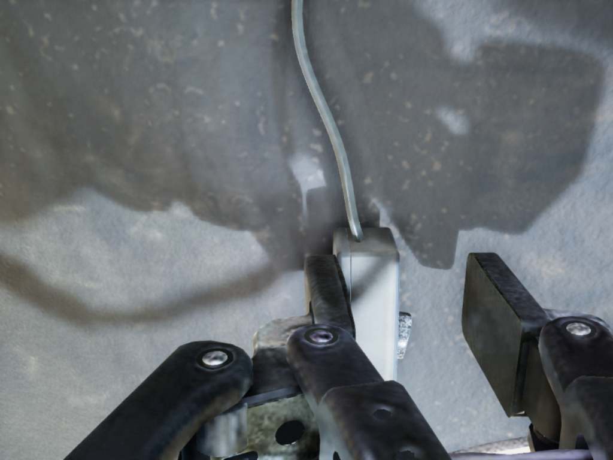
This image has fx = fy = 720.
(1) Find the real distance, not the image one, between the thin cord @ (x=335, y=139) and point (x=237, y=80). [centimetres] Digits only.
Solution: 2.9
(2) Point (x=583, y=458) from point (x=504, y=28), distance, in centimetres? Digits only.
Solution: 10.0
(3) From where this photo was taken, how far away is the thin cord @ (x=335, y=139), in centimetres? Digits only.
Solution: 16.4
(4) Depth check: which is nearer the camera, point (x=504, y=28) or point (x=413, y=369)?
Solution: point (x=504, y=28)
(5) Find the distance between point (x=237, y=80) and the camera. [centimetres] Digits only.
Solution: 17.4
